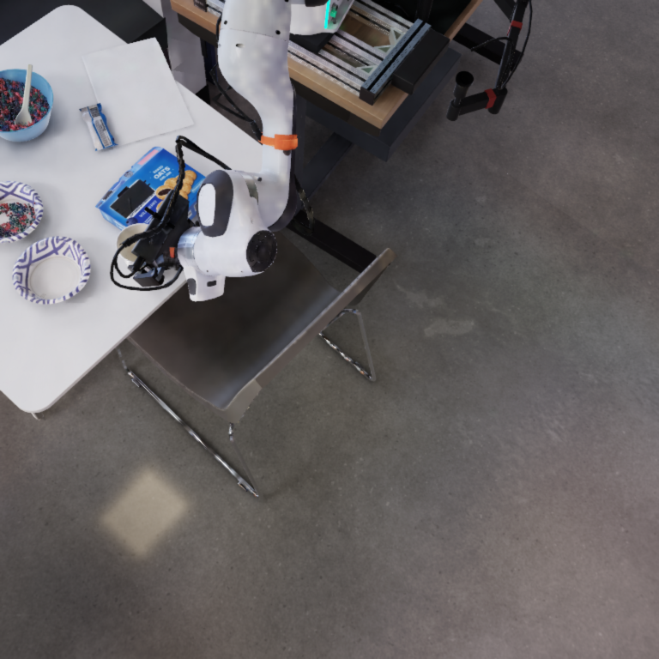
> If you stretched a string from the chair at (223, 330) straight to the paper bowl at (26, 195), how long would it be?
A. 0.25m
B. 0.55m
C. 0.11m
B.
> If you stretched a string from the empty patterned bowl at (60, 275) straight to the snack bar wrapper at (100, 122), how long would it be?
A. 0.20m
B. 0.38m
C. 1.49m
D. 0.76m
B.
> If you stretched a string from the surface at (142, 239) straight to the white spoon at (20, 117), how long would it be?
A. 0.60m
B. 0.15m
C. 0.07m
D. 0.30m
A.
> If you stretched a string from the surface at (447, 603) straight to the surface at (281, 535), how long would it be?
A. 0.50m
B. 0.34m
A.
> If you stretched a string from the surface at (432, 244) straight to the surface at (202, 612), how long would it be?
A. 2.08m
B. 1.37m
B.
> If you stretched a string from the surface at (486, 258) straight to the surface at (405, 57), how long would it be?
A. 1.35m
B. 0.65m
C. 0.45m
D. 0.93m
D.
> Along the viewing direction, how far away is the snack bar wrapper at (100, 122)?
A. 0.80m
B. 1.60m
B.
